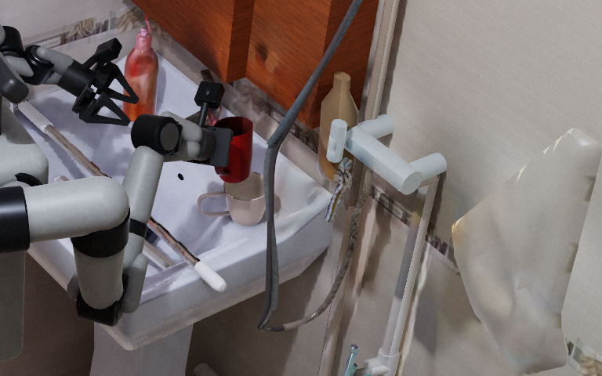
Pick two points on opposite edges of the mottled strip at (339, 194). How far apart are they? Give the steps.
Physical size: about 11.9 cm
Endpoints: (332, 223), (349, 158)
Size in the image = sqrt((349 - 332)^2 + (223 - 158)^2) = 67 px
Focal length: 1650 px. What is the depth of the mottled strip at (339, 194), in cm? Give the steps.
Depth = focal length * physical size / size in the image = 1650 * 11.9 / 67 = 293.1 cm
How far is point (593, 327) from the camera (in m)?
2.645
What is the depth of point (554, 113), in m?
2.558
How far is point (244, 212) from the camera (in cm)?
304.4
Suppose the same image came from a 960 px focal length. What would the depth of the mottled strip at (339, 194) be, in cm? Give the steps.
Depth = focal length * physical size / size in the image = 960 * 11.9 / 67 = 170.5 cm
